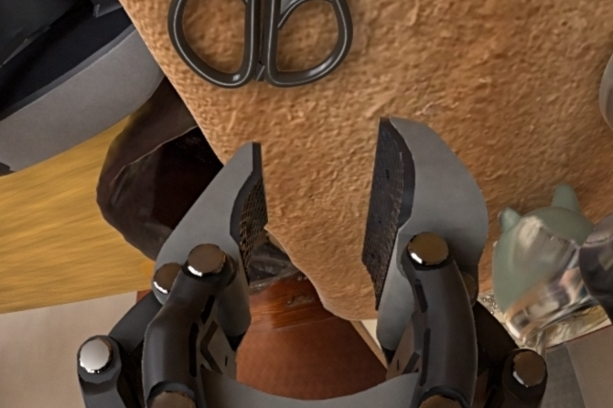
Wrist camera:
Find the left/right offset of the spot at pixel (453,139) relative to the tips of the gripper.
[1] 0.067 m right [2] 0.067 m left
1
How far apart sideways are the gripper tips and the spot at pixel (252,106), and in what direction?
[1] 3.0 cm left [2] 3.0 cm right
1
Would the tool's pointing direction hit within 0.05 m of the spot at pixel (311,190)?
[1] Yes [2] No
2
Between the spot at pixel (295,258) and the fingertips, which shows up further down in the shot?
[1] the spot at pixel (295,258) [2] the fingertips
1
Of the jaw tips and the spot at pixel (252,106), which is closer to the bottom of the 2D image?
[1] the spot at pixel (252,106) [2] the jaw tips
2
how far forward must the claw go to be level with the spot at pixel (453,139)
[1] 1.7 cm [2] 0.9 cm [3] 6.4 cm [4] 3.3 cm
3
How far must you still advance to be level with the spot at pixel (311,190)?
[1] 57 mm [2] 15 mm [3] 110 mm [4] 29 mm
1
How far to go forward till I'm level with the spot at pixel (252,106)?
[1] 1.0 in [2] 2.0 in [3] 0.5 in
2
